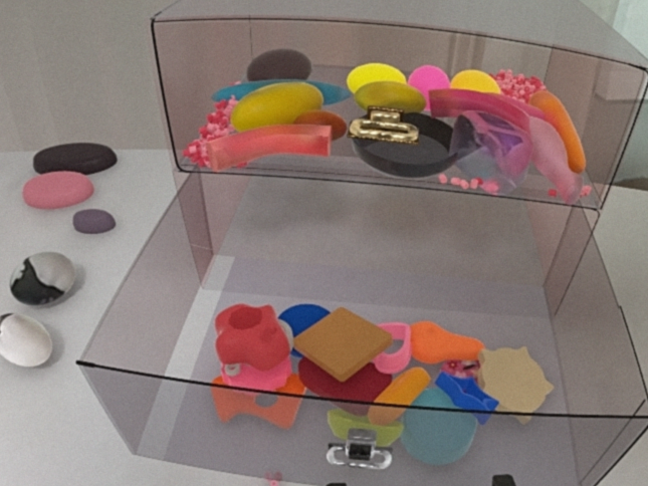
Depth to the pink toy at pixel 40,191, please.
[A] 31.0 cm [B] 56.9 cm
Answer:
[B]
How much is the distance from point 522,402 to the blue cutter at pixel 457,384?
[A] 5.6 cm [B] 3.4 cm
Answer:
[A]
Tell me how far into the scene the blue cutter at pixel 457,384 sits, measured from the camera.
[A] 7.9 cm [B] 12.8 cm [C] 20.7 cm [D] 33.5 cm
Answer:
[D]
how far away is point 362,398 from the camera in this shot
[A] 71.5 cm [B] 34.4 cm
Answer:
[B]
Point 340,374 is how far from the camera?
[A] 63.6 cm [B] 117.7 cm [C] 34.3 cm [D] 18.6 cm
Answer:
[C]
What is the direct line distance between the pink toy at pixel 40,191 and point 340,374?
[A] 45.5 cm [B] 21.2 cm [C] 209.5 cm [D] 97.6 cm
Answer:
[A]
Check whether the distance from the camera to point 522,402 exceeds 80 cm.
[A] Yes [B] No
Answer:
[B]
